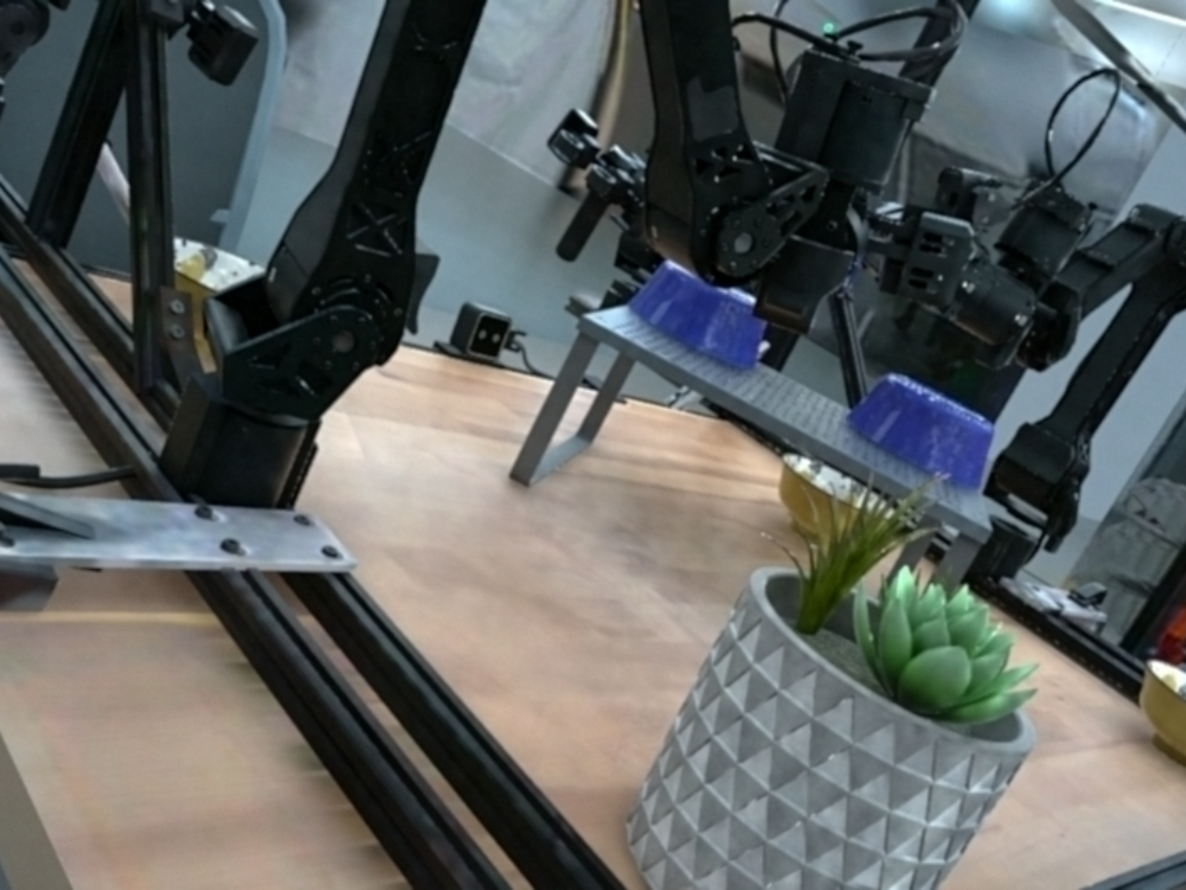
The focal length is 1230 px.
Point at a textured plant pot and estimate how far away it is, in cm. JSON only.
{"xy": [905, 746], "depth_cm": 45.3}
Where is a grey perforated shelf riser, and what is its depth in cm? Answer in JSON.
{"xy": [633, 333], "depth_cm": 90.4}
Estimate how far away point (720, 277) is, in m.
0.663
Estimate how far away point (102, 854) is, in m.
0.393
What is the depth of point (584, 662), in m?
0.680
